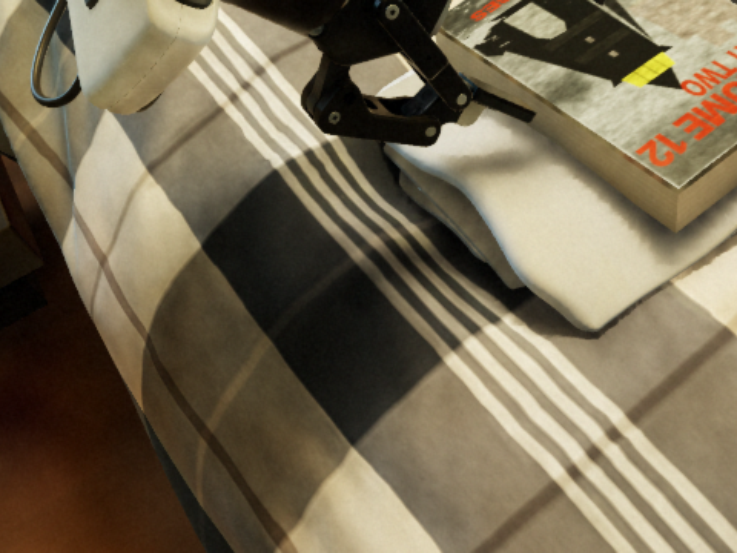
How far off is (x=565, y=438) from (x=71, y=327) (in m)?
1.017

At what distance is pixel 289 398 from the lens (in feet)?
1.459

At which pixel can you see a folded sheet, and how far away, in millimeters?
[561,225], 408 millimeters

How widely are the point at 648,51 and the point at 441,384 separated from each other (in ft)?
0.613

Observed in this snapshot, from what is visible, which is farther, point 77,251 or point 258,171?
point 77,251

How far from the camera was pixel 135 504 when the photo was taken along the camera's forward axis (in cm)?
110.8

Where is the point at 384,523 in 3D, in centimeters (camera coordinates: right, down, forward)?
(0.7, 11.1, 40.3)

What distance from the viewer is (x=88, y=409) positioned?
1.191 metres

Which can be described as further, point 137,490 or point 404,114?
point 137,490

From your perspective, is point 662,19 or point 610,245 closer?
point 610,245

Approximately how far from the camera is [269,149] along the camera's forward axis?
50.6 cm

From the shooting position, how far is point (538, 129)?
0.449 m

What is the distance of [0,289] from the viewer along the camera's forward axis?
115.6 centimetres

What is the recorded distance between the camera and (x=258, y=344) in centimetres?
46.0

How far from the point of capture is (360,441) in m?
0.414

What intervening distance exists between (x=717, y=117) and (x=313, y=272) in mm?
204

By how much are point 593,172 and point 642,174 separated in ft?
0.122

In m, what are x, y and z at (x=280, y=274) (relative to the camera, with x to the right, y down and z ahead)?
(-0.046, -0.001, 0.466)
